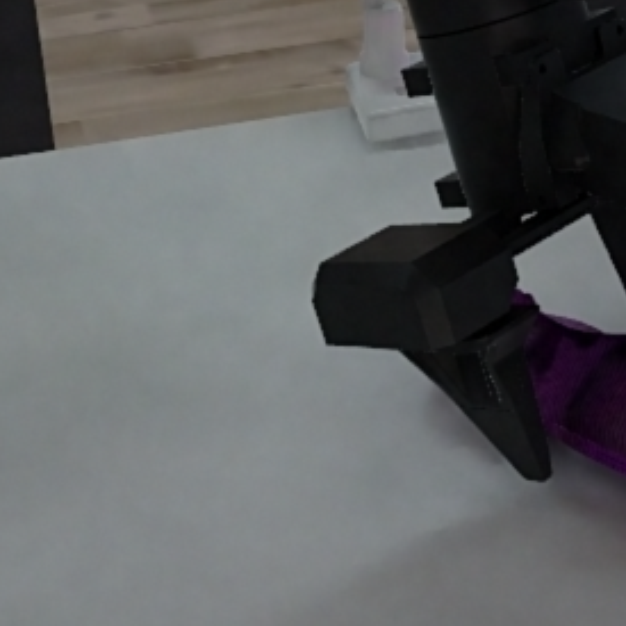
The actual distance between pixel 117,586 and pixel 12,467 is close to 3.2 inches.
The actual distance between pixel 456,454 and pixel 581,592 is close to 3.3 inches.
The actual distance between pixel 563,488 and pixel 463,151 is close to 4.9 inches.
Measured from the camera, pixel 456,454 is 24.0 inches away.
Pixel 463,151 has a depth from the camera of 22.2 inches.
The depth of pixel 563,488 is 23.2 inches.
